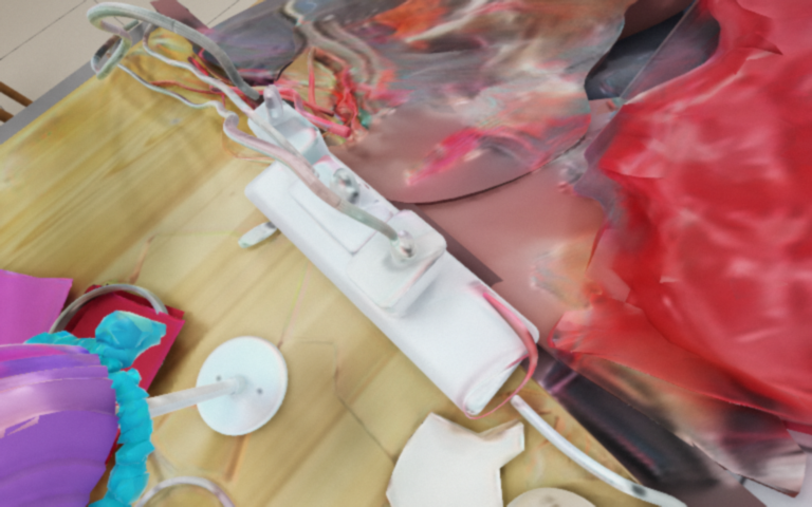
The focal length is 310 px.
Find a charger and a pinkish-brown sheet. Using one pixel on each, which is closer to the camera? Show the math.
Charger: at (384, 271), depth: about 14.1 cm
Pinkish-brown sheet: at (504, 224), depth: about 22.5 cm
Comparison: 14.1 < 22.5
Answer: charger
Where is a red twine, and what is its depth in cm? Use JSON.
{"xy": [339, 131], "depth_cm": 21.1}
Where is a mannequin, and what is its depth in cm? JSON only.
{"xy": [65, 408], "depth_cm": 7.5}
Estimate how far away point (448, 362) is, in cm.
17.8
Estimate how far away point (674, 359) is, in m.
0.183
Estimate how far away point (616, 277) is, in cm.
19.6
